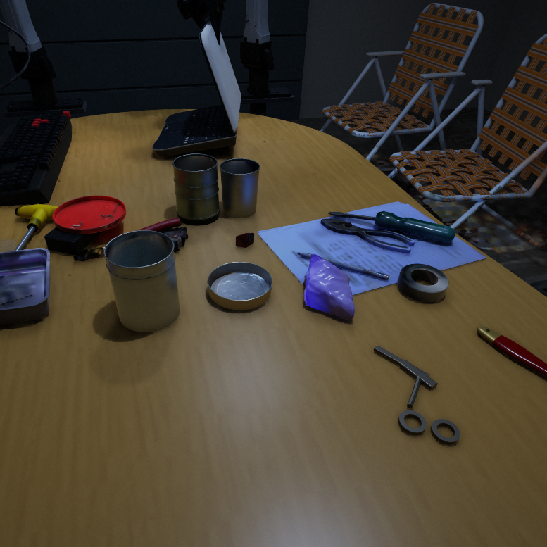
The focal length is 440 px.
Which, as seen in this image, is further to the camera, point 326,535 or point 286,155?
point 286,155

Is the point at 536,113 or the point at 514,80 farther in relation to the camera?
the point at 514,80

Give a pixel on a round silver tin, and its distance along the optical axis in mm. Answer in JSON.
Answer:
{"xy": [228, 285], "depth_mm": 649}

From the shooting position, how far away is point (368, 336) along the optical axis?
0.581m

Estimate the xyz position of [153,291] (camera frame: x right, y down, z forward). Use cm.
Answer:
(-14.6, 2.2, 52.9)

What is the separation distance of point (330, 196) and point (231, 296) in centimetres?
37.5

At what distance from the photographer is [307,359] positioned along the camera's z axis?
21.28 inches

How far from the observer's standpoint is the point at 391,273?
695 millimetres

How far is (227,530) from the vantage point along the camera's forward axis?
36.9cm

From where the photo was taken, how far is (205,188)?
755 mm

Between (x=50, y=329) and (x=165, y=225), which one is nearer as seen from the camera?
(x=50, y=329)

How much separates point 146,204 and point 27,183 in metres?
0.225

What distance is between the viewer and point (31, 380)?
48.8cm

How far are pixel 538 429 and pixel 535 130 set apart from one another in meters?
1.802

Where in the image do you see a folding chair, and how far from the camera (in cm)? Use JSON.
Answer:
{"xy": [535, 105], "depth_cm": 195.2}

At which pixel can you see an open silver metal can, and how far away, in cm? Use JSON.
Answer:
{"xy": [144, 263], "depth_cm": 59.5}

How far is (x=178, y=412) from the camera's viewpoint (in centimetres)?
46.5

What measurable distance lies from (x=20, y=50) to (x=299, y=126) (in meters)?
0.741

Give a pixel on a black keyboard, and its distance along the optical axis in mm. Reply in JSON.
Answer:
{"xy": [10, 181], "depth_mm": 813}

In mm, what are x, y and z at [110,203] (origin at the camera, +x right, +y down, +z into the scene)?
(-292, -125, 787)

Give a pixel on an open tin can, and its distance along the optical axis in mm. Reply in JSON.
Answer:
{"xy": [204, 175], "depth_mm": 742}

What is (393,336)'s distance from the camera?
582 mm
